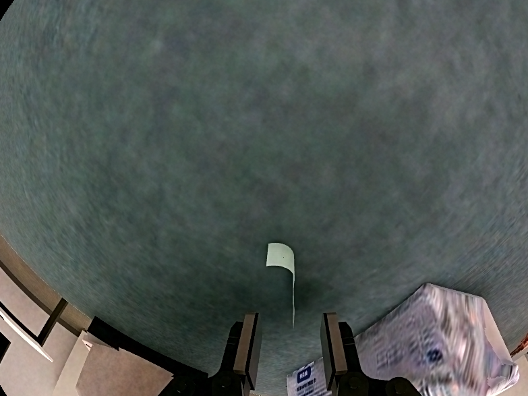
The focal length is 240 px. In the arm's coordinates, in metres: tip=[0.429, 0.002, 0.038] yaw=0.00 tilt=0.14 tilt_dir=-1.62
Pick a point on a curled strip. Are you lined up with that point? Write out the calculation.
Curled strip: at (276, 255)
Where the gripper would land: (291, 280)
Gap right in the image ≈ -0.008 m
Gap up in the image ≈ 0.032 m
Image right, in the arm's axes = (cos(yaw), sin(yaw)) = (cos(0.00), sin(0.00)) = (1.000, 0.000)
Image up, in the arm's axes = (-sin(yaw), cos(yaw)) = (0.000, 1.000)
Move = gap right × image right + gap up × image up = -0.008 × (1.000, 0.000) + 0.032 × (0.000, 1.000) = (-0.008, 0.032) m
New position = tip + move = (0.429, 0.002) + (-0.008, 0.032) = (0.421, 0.034) m
Length of the move = √((-0.008)² + 0.032²) = 0.033 m
Lined up (within 0.02 m)? 0.033 ≥ 0.02, so no
